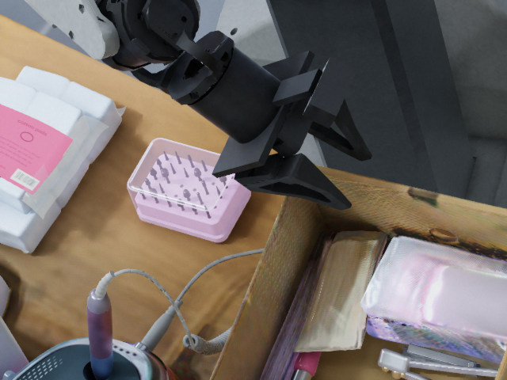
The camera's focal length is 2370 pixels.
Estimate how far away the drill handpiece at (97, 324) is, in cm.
180.1
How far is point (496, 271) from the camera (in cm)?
187.3
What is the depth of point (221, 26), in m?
2.64
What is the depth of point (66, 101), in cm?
204.5
